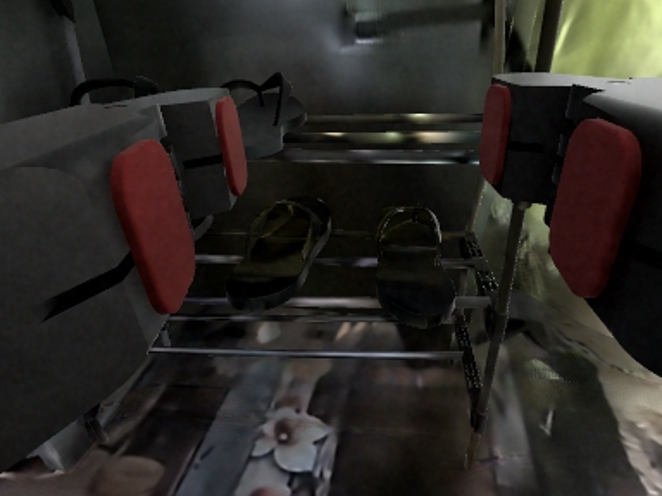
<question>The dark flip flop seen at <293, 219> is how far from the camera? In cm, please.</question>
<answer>About 58.7 centimeters.</answer>
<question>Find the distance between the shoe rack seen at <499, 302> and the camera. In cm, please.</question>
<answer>Close to 39.5 centimeters.</answer>
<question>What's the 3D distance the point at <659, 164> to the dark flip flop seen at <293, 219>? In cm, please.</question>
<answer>Looks like 54.3 centimeters.</answer>
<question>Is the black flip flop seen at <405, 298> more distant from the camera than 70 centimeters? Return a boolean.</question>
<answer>false</answer>
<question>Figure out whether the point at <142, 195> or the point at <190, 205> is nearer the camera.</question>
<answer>The point at <142, 195>, by the look of it.</answer>
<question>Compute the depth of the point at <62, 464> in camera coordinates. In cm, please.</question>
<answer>Close to 56.6 centimeters.</answer>
